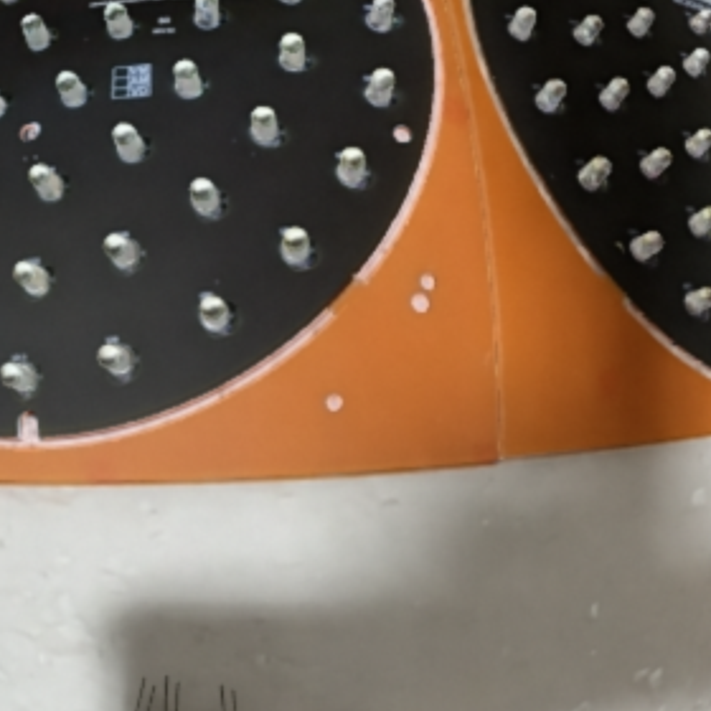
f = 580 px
Out of the spot at <92, 90> and the spot at <613, 453>, the one further from the camera is the spot at <613, 453>.
From the viewpoint of this photo, the black board @ <173, 176> is 11.4 cm away.
Measured from the camera, the spot at <666, 425> is 13.2 cm away.
The distance from the camera to the spot at <427, 176> comes out to 12.5 cm.
In camera coordinates, the spot at <346, 69> has a depth of 12.2 cm.
The camera is separated from the spot at <580, 176> by 13.0 cm.
In camera coordinates, the spot at <318, 572> has a depth of 11.7 cm.
